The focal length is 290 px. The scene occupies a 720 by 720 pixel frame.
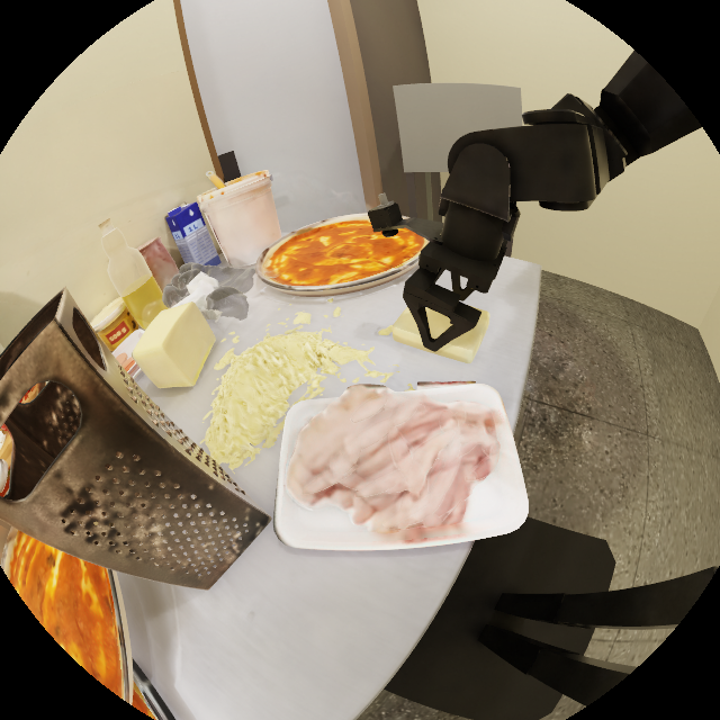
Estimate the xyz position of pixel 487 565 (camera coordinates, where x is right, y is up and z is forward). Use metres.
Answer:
(0.336, -0.540, 0.562)

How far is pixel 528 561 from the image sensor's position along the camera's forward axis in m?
0.536

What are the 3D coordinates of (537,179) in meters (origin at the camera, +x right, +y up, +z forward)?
(0.123, 0.126, 0.144)

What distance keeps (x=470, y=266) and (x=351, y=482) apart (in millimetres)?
196

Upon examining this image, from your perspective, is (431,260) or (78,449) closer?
(78,449)

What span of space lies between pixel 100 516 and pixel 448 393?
0.264 m

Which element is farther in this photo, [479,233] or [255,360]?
[255,360]

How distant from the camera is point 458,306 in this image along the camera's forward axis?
0.738ft

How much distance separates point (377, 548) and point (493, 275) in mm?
226

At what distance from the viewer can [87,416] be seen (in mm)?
76

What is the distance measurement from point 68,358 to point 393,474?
20.3 centimetres

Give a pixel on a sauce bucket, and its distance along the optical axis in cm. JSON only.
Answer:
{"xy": [234, 213], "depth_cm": 49.7}

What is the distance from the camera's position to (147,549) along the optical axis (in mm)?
109

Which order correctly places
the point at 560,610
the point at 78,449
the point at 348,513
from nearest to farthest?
the point at 78,449 → the point at 348,513 → the point at 560,610

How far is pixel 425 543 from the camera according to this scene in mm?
166

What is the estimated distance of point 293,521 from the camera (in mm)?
197

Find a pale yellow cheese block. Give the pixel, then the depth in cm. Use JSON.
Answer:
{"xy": [186, 353], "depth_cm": 32.4}

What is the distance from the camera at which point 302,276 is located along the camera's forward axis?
47.5cm

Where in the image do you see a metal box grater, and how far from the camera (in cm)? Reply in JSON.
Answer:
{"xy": [125, 441], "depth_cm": 9.3}

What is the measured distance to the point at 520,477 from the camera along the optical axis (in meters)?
0.182
